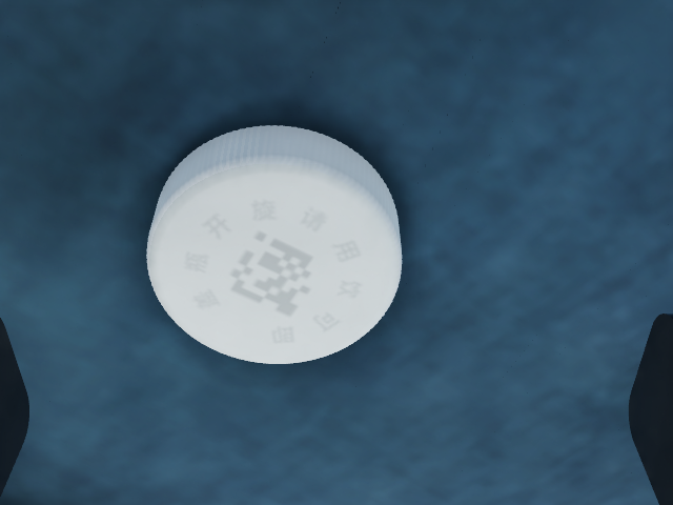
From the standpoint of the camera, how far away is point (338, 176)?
0.108 m

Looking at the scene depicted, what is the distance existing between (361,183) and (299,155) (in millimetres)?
10

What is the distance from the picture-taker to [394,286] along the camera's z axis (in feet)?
0.391

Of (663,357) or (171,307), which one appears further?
(171,307)

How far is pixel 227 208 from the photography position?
4.31 inches

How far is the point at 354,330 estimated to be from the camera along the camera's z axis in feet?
0.405

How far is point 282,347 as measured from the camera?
0.125 m

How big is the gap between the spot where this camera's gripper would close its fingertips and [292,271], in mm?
14

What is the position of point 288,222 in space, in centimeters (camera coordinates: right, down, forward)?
(-0.7, -0.4, 11.1)

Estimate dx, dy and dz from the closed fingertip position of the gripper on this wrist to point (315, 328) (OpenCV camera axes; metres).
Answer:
(-0.002, 0.001, 0.016)

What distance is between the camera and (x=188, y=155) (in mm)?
116

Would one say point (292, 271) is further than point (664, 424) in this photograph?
Yes

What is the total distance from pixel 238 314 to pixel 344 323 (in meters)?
0.017

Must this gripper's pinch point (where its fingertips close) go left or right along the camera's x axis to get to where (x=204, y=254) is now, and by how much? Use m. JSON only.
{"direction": "left", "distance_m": 0.019}

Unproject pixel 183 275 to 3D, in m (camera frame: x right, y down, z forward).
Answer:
(-0.024, 0.003, 0.116)

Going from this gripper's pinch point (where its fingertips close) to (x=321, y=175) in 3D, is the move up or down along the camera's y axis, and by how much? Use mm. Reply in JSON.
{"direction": "up", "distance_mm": 23}

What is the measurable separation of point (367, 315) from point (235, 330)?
22 mm

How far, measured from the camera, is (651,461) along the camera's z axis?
10.0 centimetres

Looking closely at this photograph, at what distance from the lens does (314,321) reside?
122 mm

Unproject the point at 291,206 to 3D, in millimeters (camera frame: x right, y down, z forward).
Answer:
(-6, -7, 110)

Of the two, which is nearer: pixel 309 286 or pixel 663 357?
pixel 663 357

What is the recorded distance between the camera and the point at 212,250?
11.4 cm
